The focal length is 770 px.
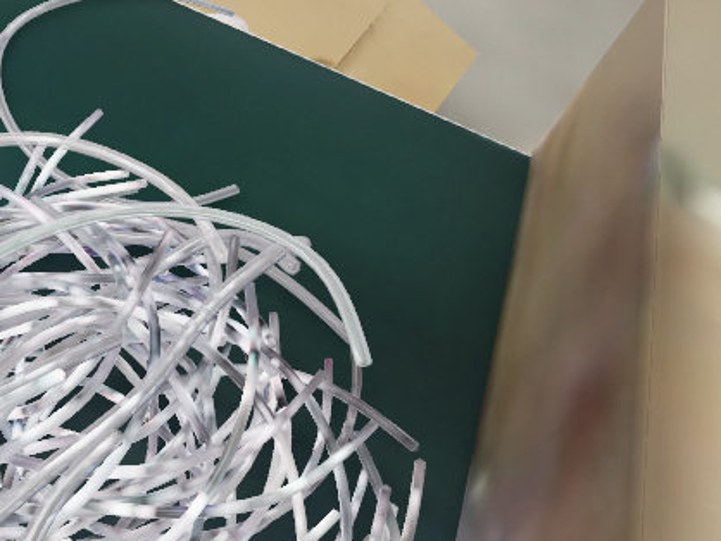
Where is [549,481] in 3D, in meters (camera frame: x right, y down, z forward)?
(0.061, 0.069, 0.266)

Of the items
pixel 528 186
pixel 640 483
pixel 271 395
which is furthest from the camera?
pixel 528 186

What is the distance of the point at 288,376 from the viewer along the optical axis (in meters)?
0.268

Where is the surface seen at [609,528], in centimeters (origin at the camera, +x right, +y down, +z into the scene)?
(6.6, 6.8, 21.9)

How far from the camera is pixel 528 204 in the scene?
42.9 centimetres

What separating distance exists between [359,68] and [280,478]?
0.896m

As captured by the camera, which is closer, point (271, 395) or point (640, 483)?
point (640, 483)

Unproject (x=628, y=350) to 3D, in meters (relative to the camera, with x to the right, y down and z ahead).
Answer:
(0.082, 0.024, 0.249)

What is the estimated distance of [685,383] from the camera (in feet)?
0.756

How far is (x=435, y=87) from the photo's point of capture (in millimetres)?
1125

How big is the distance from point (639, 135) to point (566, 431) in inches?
4.89

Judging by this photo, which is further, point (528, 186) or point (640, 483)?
point (528, 186)

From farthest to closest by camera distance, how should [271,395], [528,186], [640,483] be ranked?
[528,186] > [271,395] > [640,483]

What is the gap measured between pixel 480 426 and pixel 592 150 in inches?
5.34

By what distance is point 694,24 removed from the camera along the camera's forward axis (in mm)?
342

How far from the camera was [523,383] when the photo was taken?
32.5cm

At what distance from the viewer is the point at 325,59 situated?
103.7cm

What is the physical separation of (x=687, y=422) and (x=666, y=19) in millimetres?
196

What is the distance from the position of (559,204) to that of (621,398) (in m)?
0.153

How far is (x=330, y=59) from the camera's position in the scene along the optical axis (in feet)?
3.413

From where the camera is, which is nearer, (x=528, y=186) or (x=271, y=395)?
(x=271, y=395)

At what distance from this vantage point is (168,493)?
0.235 m

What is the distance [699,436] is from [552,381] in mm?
78
